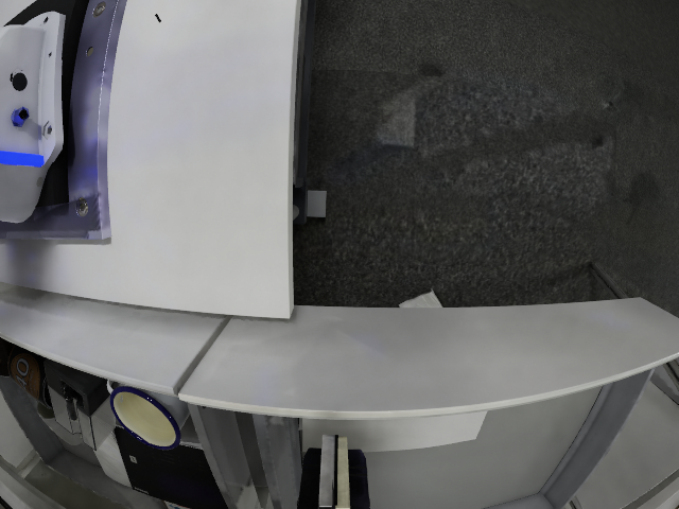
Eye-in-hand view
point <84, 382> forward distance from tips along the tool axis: 13.5 cm.
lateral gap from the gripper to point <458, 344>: Right 10.6 cm.
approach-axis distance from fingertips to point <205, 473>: 17.2 cm.
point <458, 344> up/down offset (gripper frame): Down 3.0 cm.
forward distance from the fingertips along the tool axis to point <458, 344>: 13.2 cm.
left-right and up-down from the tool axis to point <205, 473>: Left 20.2 cm; down 30.3 cm.
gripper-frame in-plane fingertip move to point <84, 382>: Left 32.3 cm; down 11.8 cm.
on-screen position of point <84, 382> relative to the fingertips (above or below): Above.
